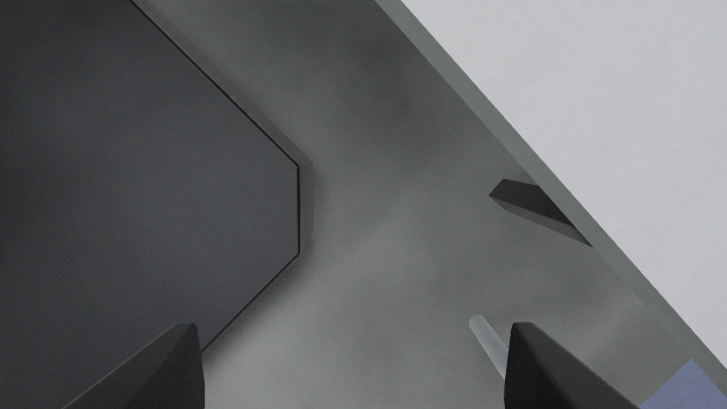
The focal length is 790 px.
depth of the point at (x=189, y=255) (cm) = 77.5
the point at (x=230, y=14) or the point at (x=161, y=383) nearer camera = point at (x=161, y=383)
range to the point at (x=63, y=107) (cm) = 76.5
